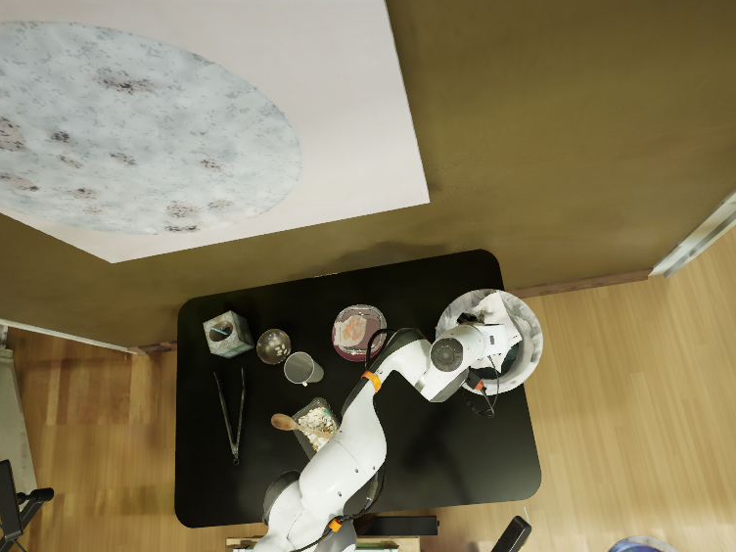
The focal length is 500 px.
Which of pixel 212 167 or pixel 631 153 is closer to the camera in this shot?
pixel 212 167

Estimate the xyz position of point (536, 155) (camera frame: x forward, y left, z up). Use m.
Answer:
(1.157, -0.393, 0.281)

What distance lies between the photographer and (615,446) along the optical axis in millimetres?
2061

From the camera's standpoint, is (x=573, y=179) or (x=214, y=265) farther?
(x=214, y=265)

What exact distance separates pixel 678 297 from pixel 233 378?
1909 mm

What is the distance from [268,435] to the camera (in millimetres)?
1676

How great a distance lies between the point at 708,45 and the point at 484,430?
1.128 meters

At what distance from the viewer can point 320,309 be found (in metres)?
1.769

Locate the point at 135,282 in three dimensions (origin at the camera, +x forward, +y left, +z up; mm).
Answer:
(1677, 789, -22)

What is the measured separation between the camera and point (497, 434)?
1.524m

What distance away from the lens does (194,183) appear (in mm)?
1033

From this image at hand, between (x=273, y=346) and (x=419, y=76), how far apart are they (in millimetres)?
1158

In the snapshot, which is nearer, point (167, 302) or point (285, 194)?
point (285, 194)

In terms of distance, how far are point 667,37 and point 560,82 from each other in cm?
17.4

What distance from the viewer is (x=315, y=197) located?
1.143 metres

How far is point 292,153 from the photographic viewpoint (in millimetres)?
965

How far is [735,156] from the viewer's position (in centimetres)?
126.1
